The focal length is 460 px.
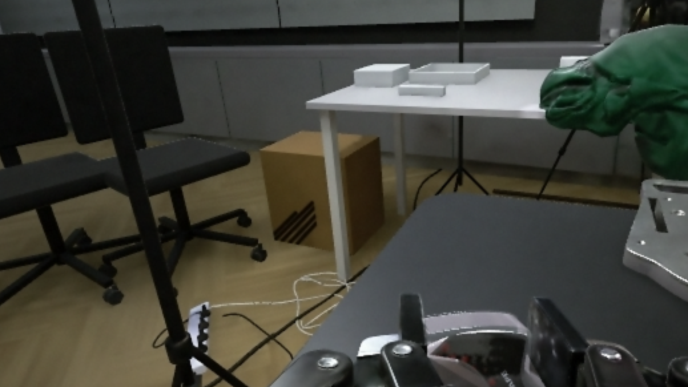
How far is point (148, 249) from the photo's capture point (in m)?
0.701

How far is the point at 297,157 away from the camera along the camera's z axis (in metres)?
1.960

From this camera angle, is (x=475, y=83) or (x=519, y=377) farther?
(x=475, y=83)

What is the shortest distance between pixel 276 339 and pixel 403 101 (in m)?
0.881

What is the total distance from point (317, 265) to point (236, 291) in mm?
339

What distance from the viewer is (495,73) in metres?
1.837

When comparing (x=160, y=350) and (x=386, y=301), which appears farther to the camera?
(x=160, y=350)

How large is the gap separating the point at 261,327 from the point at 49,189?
0.891 meters

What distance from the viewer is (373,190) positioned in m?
2.107

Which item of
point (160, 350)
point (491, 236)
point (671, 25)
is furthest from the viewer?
point (160, 350)

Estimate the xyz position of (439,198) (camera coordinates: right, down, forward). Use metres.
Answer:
(0.139, 0.008, 0.640)

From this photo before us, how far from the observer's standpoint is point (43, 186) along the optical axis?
1741 millimetres

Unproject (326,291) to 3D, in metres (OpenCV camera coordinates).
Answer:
(-0.060, 0.379, 1.774)

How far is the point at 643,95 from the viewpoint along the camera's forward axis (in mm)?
1023

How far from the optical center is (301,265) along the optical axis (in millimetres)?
1979

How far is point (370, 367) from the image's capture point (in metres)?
0.119

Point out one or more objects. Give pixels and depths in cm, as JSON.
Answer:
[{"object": "white tray", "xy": [463, 69], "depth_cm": 187.6}, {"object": "white box", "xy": [393, 75], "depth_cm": 168.3}, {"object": "green cloth", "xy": [636, 67], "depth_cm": 106.7}]

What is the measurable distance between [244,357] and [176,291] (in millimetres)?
512
